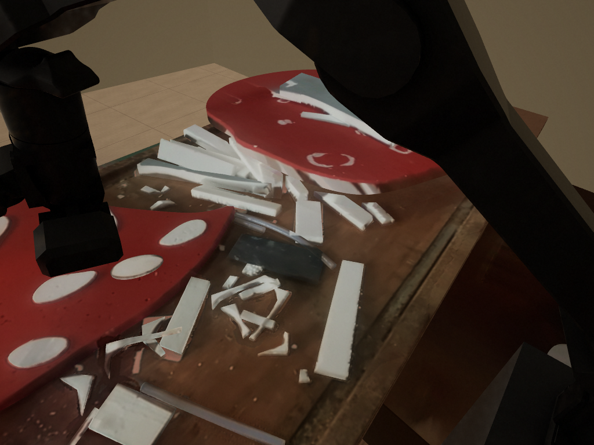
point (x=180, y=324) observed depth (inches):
14
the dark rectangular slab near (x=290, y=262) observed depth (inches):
17
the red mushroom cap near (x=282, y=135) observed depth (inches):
21
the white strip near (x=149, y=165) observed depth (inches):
22
